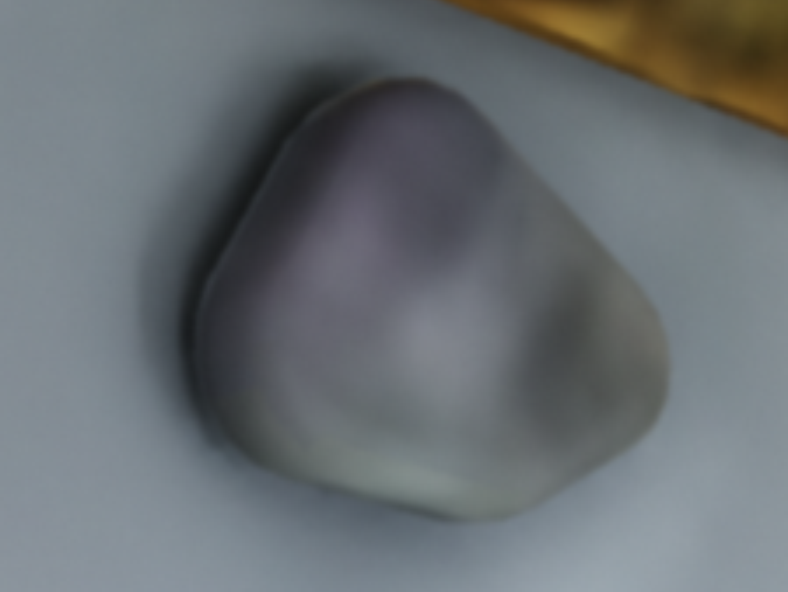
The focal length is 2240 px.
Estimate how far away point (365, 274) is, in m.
0.182
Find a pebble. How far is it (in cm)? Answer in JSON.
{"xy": [383, 338], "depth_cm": 18.2}
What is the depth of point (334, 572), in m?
0.187
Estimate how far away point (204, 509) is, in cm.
17.9
